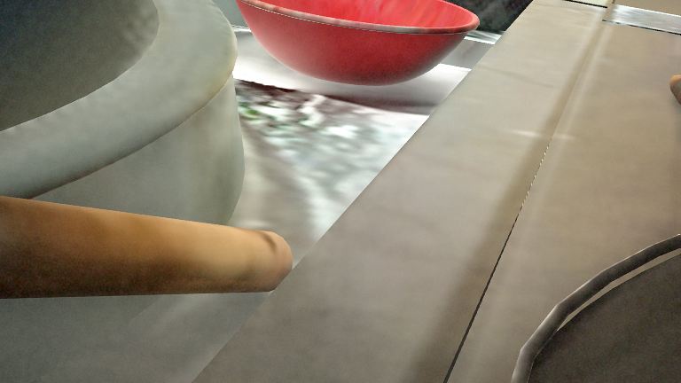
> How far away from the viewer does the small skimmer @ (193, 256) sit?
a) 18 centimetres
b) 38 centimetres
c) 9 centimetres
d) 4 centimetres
b)
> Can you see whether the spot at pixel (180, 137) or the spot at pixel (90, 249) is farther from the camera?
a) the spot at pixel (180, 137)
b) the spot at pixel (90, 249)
a)
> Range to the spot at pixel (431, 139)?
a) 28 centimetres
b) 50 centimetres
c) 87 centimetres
b)
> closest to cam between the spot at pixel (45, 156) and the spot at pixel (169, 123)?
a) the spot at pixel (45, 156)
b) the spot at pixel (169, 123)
a)
